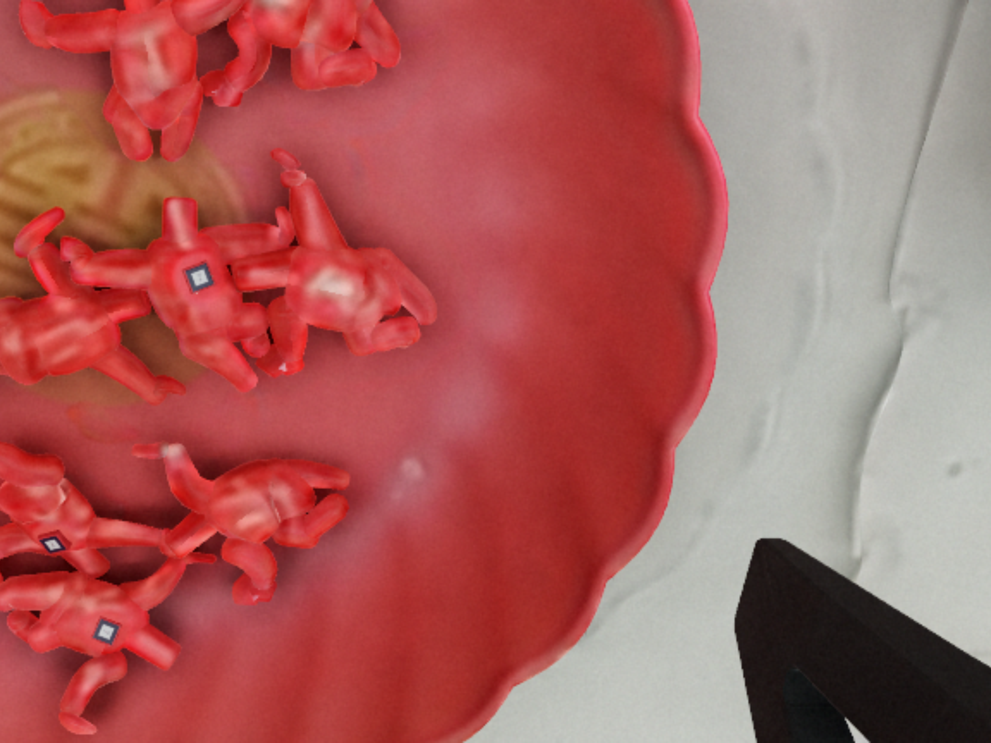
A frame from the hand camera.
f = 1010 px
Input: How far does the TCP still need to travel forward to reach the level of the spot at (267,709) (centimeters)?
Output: About 7.5 centimeters
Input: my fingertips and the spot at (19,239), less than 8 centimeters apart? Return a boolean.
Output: False
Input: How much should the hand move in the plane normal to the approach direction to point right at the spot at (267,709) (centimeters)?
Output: Left 2.6 centimeters, then down 11.4 centimeters
